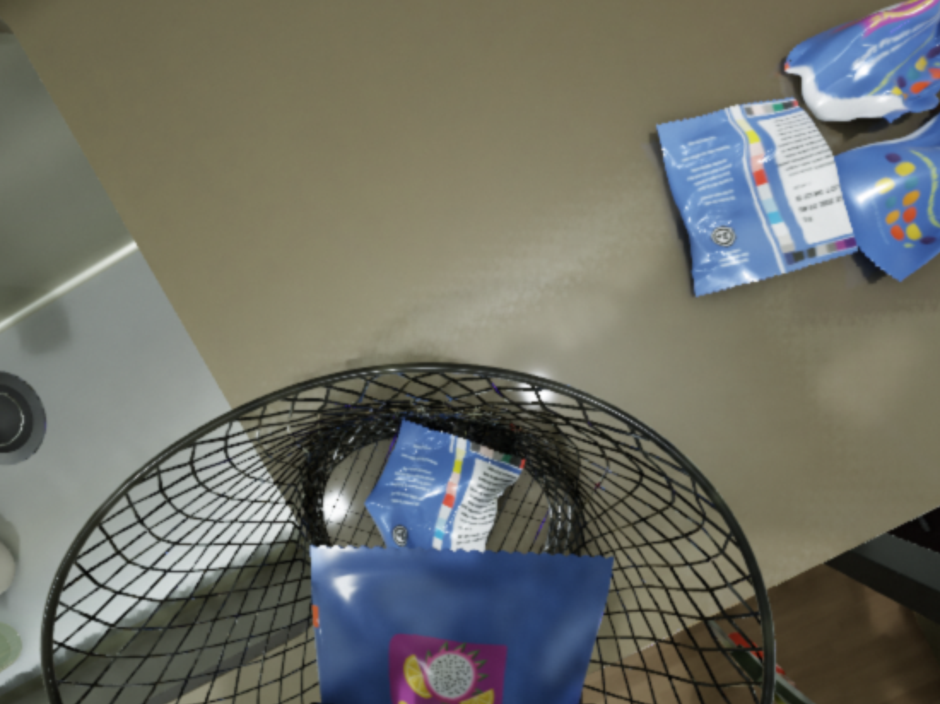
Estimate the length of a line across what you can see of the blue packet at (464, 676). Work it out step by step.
Real span ≈ 6.3 cm
Endpoints: (317, 676), (585, 676)
Apparent span = 585 − 317 = 268 px
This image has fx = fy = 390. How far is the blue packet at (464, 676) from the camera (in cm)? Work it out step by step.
Depth = focal length × real span / apparent span = 390 × 6.3 / 268 = 9.2 cm
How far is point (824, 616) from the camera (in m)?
1.142
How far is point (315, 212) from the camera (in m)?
0.204
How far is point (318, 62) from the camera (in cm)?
19.8
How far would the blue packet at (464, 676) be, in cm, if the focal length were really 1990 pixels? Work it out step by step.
Depth = focal length × real span / apparent span = 1990 × 6.3 / 268 = 46.8 cm
